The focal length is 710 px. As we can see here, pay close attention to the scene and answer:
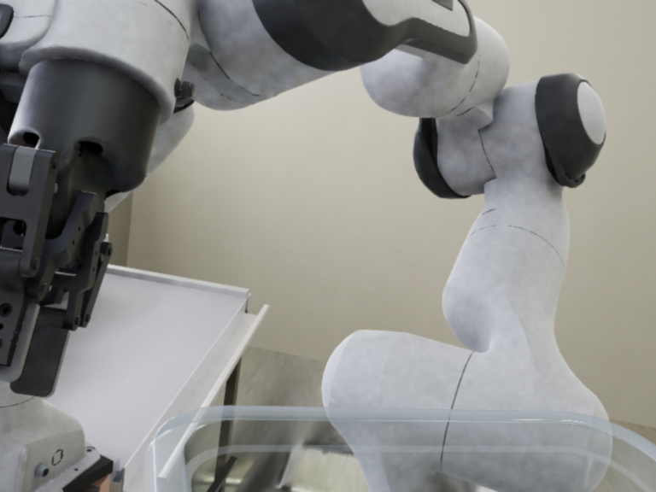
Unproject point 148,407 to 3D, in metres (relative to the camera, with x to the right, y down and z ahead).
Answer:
(-0.332, 0.298, 1.322)

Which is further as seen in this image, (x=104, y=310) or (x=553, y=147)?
(x=104, y=310)

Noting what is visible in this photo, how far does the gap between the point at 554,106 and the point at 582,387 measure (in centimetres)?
28.4

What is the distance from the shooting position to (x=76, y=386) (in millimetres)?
1358

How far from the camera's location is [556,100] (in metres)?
0.712

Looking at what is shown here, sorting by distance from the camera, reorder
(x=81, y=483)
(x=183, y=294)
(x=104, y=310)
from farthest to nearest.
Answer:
(x=183, y=294), (x=104, y=310), (x=81, y=483)

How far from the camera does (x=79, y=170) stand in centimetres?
37.4

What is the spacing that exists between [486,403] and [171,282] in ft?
5.149

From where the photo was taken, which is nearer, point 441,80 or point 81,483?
point 441,80

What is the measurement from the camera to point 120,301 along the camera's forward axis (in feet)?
6.062

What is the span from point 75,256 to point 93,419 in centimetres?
94.6

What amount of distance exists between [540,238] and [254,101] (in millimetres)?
349

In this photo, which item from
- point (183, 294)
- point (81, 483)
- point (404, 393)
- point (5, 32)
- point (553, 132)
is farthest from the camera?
point (183, 294)

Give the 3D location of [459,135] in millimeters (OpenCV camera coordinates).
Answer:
(143, -121, 773)

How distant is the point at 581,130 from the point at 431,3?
0.274 metres

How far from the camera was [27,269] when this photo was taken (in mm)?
325

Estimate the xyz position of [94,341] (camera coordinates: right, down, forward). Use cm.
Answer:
(-51.3, 20.9, 157.5)

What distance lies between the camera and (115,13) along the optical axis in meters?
0.389

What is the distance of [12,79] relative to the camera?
40.7 centimetres

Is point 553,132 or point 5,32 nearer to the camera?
point 5,32

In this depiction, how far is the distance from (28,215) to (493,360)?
1.349 ft

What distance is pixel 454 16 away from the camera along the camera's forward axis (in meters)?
0.553

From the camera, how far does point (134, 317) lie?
5.745 feet
